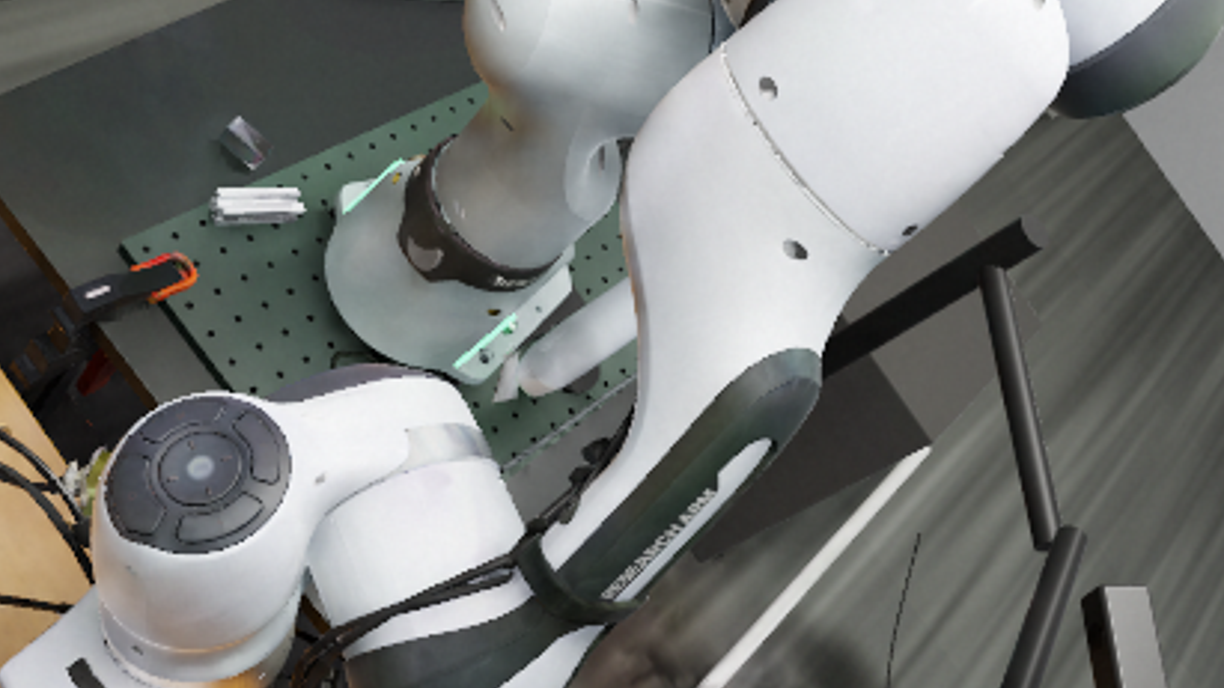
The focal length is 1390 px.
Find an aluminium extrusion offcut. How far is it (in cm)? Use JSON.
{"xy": [251, 209], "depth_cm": 104.2}
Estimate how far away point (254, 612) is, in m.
0.59
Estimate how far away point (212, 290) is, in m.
1.02
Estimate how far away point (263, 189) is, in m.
1.06
